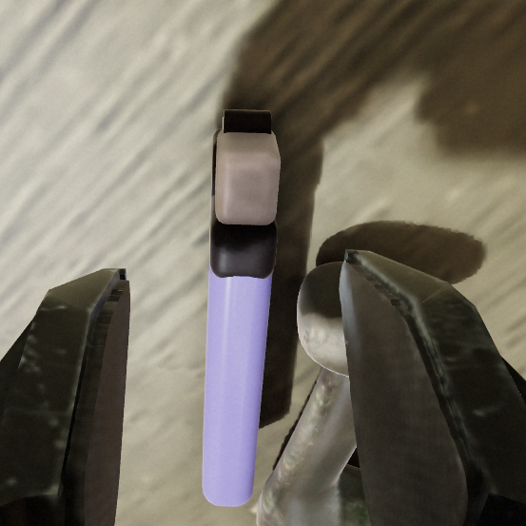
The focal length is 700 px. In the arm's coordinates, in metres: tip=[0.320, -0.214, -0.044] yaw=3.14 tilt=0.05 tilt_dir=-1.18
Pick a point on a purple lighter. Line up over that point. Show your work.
Purple lighter: at (229, 351)
Going straight down, the gripper lands at: (230, 241)
Error right in the picture ≈ 0.001 m
Error up in the picture ≈ -0.023 m
Picture right, in the arm's axes = (cos(yaw), sin(yaw)) = (cos(3.14), sin(3.14)) = (-1.000, 0.002)
Picture up, in the arm's axes = (-sin(yaw), cos(yaw)) = (-0.002, -1.000)
Move = error right × picture right + error up × picture up = 0.001 × (-1.000, 0.002) + (-0.023) × (-0.002, -1.000) = (-0.001, 0.023) m
New position = tip + move = (0.320, -0.214) + (-0.001, 0.023) = (0.319, -0.191) m
Distance to move = √((-0.001)² + 0.023²) = 0.023 m
Lined up to begin with (within 0.02 m)? 0.023 ≥ 0.02, so no
